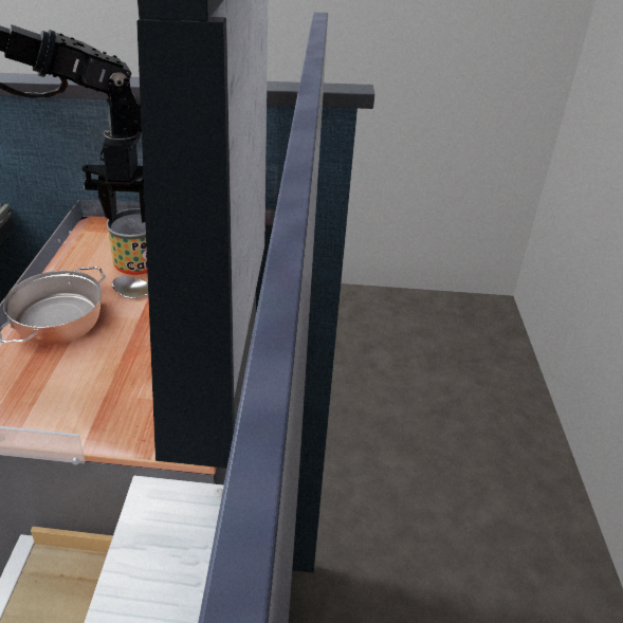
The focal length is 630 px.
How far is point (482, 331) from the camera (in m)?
2.09
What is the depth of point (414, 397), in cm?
184.3
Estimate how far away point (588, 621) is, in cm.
131.0
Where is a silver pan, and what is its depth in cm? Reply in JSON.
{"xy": [35, 298], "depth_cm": 75.9}
